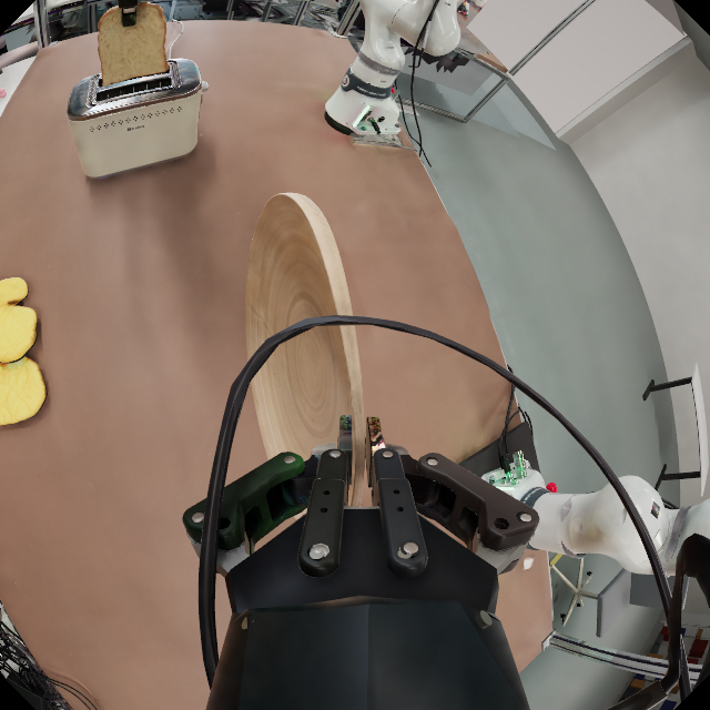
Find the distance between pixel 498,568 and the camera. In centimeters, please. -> 8.6cm
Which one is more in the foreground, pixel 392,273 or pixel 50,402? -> Pixel 50,402
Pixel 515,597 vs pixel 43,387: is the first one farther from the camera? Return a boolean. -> True
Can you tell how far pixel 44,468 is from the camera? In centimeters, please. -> 32.9cm
